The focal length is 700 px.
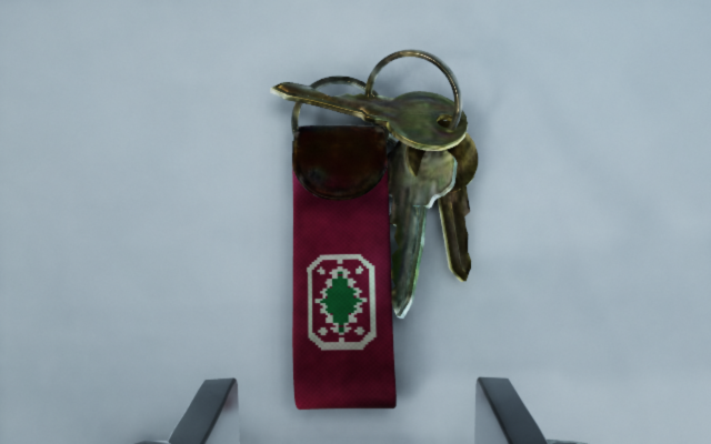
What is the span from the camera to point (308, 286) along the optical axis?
0.195m

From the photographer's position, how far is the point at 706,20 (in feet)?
0.737

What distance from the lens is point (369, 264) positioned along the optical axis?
0.644ft

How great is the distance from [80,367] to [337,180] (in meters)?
0.091

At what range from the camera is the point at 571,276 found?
0.675ft

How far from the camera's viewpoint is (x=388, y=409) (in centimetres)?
19.7

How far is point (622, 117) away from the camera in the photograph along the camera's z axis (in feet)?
0.713

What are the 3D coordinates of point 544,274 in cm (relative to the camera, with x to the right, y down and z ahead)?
(5.6, 1.6, 20.6)

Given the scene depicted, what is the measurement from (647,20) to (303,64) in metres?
0.112

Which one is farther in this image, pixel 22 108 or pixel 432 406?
pixel 22 108

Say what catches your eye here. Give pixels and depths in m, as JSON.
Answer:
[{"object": "keys", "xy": [329, 347], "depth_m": 0.190}]

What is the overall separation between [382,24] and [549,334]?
110mm

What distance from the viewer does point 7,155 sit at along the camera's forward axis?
0.214 m

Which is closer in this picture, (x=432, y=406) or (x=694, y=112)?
(x=432, y=406)

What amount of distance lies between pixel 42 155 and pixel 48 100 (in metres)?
0.018

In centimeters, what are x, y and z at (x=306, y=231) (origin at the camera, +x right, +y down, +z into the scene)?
(-1.4, 0.3, 19.9)

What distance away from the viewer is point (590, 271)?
0.676 ft
